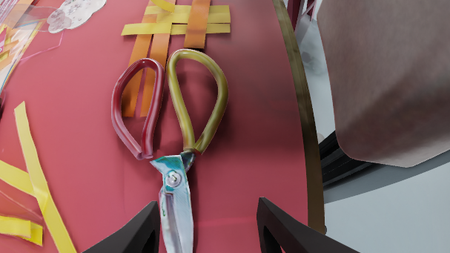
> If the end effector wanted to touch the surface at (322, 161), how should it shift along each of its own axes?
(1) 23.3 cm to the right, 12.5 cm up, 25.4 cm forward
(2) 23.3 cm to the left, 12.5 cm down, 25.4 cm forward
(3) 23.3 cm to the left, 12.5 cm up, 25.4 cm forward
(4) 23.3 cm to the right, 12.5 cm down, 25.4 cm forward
4
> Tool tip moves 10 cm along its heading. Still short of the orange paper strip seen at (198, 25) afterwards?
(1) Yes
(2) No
1
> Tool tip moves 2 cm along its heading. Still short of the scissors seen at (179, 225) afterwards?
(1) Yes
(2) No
1
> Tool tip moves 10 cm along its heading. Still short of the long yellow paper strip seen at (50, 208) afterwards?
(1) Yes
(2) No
2
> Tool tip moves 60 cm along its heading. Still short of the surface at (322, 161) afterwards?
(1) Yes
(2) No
2
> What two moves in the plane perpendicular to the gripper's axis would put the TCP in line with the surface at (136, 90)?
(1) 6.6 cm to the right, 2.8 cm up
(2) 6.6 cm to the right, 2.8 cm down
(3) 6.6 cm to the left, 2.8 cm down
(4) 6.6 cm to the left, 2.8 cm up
4
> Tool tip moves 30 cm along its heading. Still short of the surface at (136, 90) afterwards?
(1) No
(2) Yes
1
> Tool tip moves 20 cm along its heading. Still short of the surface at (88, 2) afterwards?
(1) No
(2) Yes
2
